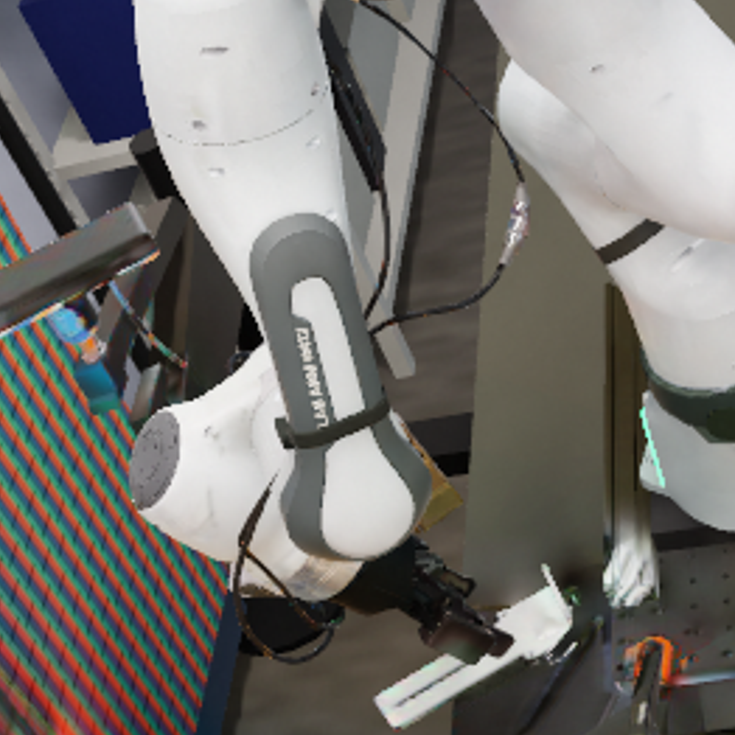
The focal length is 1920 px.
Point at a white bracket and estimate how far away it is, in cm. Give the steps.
Location: (540, 621)
Endpoints: (393, 729), (560, 598)
Apparent size = sqrt((560 - 393)^2 + (729 - 598)^2) = 212 px
Actual size: about 17.1 cm
Depth = focal length * actual size / apparent size = 1920 * 17.1 / 212 = 154.9 cm
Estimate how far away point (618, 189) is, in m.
1.264
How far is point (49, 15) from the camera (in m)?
2.762
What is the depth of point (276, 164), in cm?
112.8
